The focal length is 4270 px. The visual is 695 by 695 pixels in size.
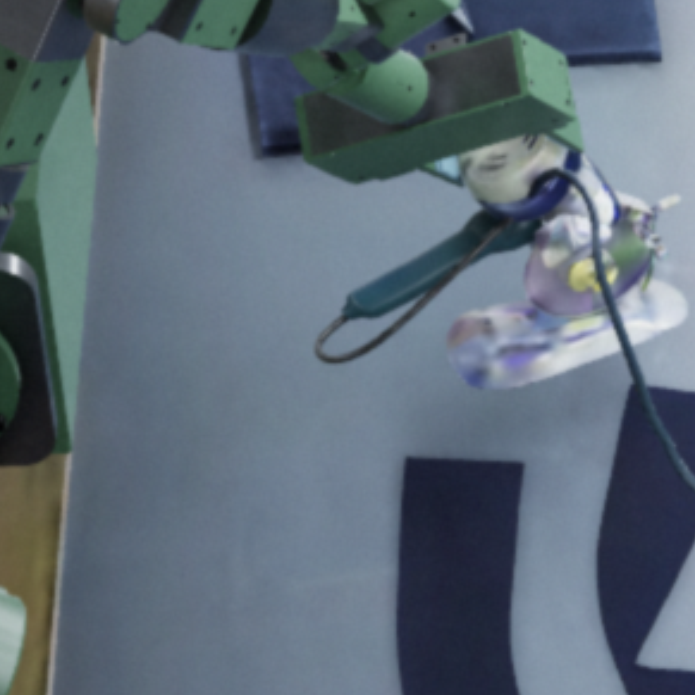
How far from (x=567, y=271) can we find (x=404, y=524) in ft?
0.65

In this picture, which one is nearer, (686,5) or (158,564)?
(158,564)

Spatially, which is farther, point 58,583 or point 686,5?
point 686,5

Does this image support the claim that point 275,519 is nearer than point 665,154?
Yes

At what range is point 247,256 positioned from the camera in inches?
118.89

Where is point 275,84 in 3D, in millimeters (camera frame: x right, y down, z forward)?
(-53, -193, 3137)

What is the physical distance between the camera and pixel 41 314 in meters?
2.41

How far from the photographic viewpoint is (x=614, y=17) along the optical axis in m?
3.17

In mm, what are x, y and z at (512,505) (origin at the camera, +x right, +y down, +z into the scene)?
(109, 104, 2821)

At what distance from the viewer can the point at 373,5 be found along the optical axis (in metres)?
2.42

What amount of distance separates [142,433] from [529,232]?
0.33 metres

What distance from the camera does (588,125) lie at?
3.10 metres

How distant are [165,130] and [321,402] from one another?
315 millimetres

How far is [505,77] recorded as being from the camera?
255.4cm

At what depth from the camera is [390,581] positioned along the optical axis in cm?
278.2

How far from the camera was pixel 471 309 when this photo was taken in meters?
2.97

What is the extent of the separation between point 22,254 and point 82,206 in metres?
0.21
